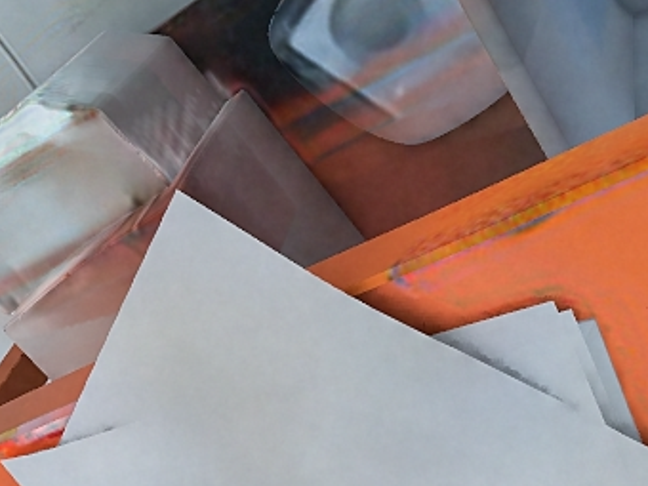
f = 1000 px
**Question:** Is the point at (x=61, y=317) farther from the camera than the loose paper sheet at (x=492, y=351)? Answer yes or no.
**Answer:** Yes

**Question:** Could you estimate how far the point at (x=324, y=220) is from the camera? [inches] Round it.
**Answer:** Approx. 47 inches

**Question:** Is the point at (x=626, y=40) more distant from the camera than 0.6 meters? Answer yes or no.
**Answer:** Yes

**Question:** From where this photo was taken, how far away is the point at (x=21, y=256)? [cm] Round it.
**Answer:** Approx. 109 centimeters

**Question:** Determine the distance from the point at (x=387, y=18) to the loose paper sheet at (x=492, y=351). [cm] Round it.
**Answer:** Approx. 76 centimeters

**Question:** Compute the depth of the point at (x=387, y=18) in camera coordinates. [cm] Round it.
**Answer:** Approx. 106 centimeters

